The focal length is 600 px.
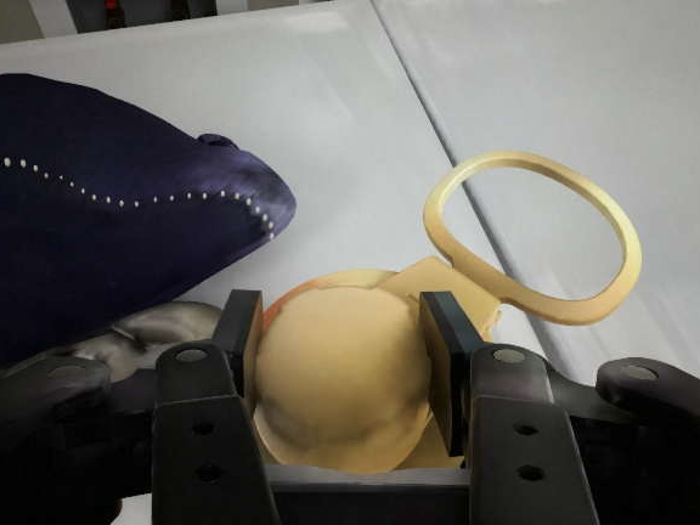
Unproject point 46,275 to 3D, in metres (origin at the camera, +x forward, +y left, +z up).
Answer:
(0.380, 0.196, -0.008)

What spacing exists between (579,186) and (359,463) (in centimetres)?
10.8

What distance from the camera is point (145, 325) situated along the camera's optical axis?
0.40m

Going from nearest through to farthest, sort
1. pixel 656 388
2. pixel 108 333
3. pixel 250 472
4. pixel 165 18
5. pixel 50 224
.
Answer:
pixel 250 472, pixel 656 388, pixel 50 224, pixel 108 333, pixel 165 18

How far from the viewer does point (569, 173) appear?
0.18m

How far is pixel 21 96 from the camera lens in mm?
390

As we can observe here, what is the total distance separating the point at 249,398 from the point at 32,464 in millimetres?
40

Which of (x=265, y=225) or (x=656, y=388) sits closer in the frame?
(x=656, y=388)

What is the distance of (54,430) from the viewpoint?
0.291 feet

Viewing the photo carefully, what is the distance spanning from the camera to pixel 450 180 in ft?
0.66

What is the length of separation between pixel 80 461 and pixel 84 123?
1.182ft

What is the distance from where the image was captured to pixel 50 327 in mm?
387

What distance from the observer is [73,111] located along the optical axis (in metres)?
0.40

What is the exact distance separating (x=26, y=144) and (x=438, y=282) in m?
0.32

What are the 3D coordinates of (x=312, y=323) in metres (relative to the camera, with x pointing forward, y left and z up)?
(0.135, 0.008, -0.014)

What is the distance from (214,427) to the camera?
0.07 m

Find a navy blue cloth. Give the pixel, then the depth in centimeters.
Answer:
[29,201], 36.8 centimeters

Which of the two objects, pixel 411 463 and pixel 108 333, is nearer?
pixel 411 463
